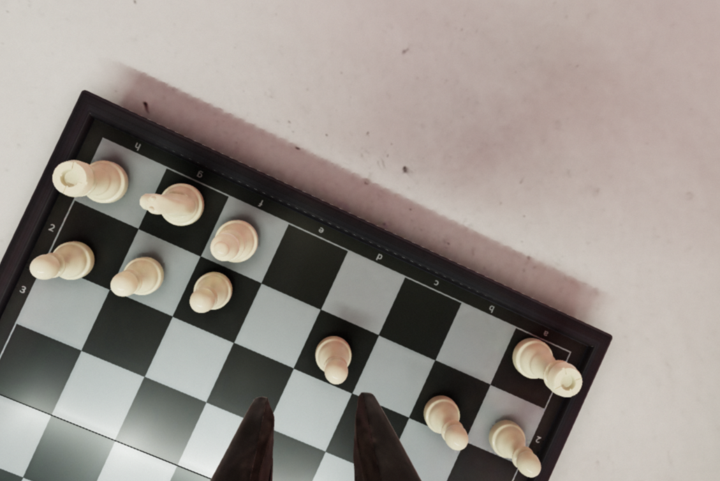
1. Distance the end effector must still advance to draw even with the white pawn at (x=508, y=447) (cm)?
4.0cm
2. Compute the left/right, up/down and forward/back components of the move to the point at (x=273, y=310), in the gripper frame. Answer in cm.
1.8cm to the left, 2.8cm down, 7.1cm forward
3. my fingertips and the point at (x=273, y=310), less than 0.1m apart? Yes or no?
yes
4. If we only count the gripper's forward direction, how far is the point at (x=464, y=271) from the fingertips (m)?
0.078m
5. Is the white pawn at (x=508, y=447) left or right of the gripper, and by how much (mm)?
79mm to the right
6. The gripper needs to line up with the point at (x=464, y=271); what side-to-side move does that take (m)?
0.064m to the right
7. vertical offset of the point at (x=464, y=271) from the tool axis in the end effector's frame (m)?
0.016m down
